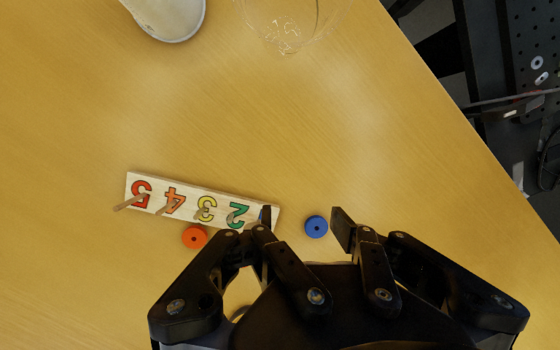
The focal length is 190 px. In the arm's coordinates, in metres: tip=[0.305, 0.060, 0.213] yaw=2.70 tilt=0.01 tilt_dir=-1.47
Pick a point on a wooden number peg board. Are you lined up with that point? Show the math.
Wooden number peg board: at (189, 197)
Where the gripper would land: (287, 178)
Gap right in the picture ≈ -0.138 m
Gap up in the picture ≈ -0.026 m
Picture right, in the arm's axes = (cos(yaw), sin(yaw)) = (cos(2.70), sin(2.70)) = (-0.904, 0.427)
Picture up, in the arm's axes = (-sin(yaw), cos(yaw)) = (-0.427, -0.904)
Move = gap right * picture right + gap up * picture up = -0.138 * (-0.904, 0.427) + (-0.026) * (-0.427, -0.904) = (0.136, -0.035) m
New position = tip + move = (0.305, 0.060) + (0.136, -0.035) = (0.441, 0.025) m
Distance to move = sqrt(0.136^2 + (-0.035)^2) = 0.140 m
Lined up (within 0.02 m)? 0.140 >= 0.02, so no
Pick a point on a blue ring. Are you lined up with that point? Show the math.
Blue ring: at (316, 233)
Where the gripper would land: (287, 178)
Gap right in the picture ≈ 0.049 m
Gap up in the picture ≈ -0.085 m
Picture right, in the arm's axes = (cos(yaw), sin(yaw)) = (cos(2.70), sin(2.70)) = (-0.904, 0.427)
Picture up, in the arm's axes = (-sin(yaw), cos(yaw)) = (-0.427, -0.904)
Move = gap right * picture right + gap up * picture up = 0.049 * (-0.904, 0.427) + (-0.085) * (-0.427, -0.904) = (-0.008, 0.098) m
New position = tip + move = (0.305, 0.060) + (-0.008, 0.098) = (0.297, 0.158) m
Distance to move = sqrt((-0.008)^2 + 0.098^2) = 0.098 m
Lined up (within 0.02 m)? 0.098 >= 0.02, so no
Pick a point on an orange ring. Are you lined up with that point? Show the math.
Orange ring: at (188, 240)
Where the gripper would land: (287, 178)
Gap right in the picture ≈ -0.147 m
Gap up in the picture ≈ -0.097 m
Picture right, in the arm's axes = (cos(yaw), sin(yaw)) = (cos(2.70), sin(2.70)) = (-0.904, 0.427)
Picture up, in the arm's axes = (-sin(yaw), cos(yaw)) = (-0.427, -0.904)
Move = gap right * picture right + gap up * picture up = -0.147 * (-0.904, 0.427) + (-0.097) * (-0.427, -0.904) = (0.174, 0.025) m
New position = tip + move = (0.305, 0.060) + (0.174, 0.025) = (0.479, 0.085) m
Distance to move = sqrt(0.174^2 + 0.025^2) = 0.176 m
Lined up (within 0.02 m)? 0.176 >= 0.02, so no
